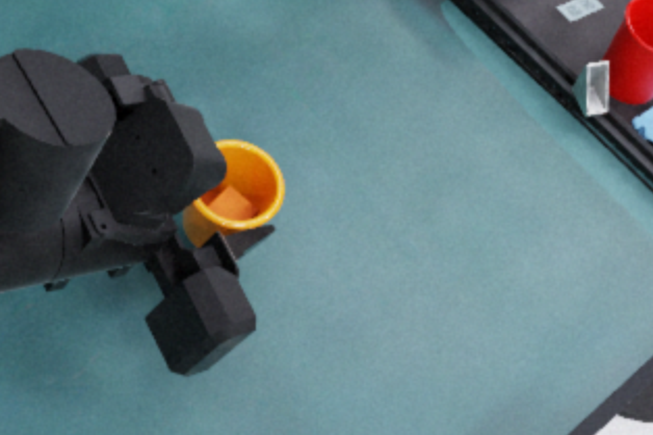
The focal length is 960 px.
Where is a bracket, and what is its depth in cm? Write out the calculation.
Pixel: (591, 84)
Opposite edges: (590, 65), (590, 116)
Apparent span = 116 − 65 = 51 px
Real span ≈ 3.9 cm
Distance from the camera = focal length × real span / apparent span = 960 × 3.9 / 51 = 73.4 cm
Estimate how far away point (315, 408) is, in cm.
60.6
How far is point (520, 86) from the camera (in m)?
0.759
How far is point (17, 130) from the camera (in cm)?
39.1
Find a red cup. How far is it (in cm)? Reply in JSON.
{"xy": [633, 65], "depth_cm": 73.0}
